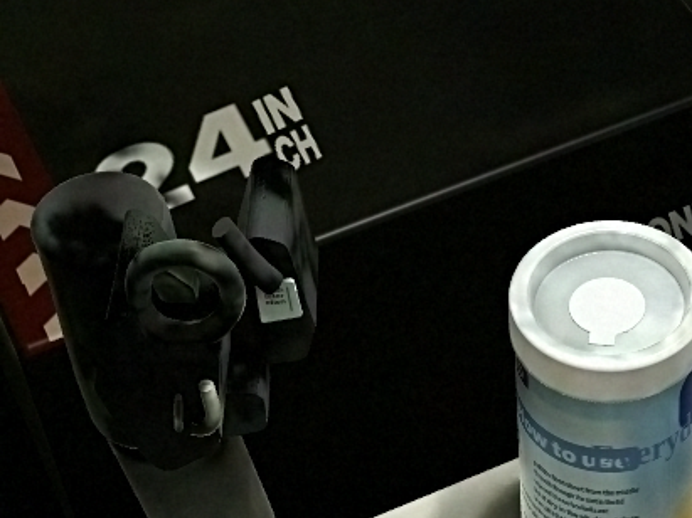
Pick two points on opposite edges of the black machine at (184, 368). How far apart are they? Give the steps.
Actual size ≈ 12.8 cm
Edges: (84, 400), (314, 328)
Size in pixels = sqrt((314 - 84)^2 + (400 - 328)^2) = 241 px
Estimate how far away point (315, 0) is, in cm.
221.6
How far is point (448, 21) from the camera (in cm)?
218.6
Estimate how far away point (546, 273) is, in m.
1.18
